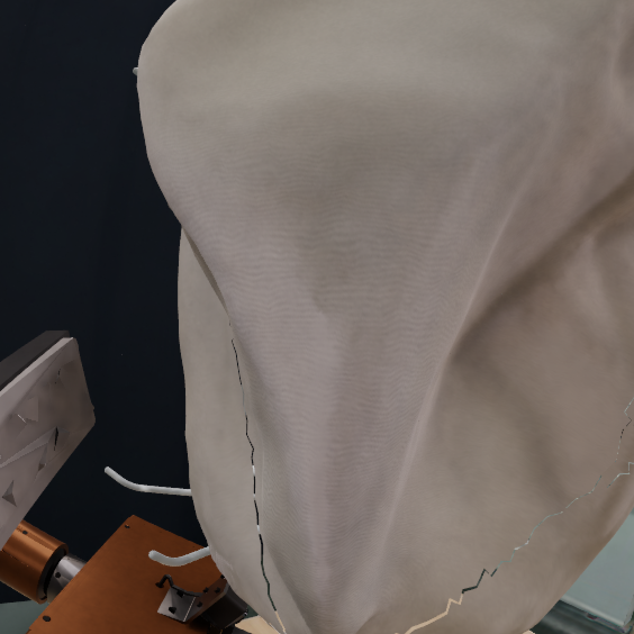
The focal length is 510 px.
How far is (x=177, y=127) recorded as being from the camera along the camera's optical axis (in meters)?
0.065

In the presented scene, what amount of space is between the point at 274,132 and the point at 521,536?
133mm

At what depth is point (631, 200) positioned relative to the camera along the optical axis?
105mm

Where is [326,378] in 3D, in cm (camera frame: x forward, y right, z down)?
(6.0, 0.1, 0.7)

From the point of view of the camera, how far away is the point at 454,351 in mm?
119

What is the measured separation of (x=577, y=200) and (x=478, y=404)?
2.31 inches

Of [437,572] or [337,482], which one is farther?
[437,572]

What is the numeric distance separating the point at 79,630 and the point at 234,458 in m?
0.158

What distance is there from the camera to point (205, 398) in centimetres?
15.9

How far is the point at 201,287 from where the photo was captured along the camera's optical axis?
0.515 ft

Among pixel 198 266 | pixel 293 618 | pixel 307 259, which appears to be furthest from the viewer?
pixel 198 266

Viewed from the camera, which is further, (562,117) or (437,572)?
(437,572)

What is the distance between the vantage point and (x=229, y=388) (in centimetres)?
14.8

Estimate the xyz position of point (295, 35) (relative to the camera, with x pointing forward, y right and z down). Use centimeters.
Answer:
(7.0, -0.4, -4.3)

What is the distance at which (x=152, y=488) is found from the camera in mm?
228

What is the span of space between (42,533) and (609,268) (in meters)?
0.324

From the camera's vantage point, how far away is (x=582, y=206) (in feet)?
0.325

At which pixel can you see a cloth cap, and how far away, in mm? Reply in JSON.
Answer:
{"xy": [337, 99], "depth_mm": 61}
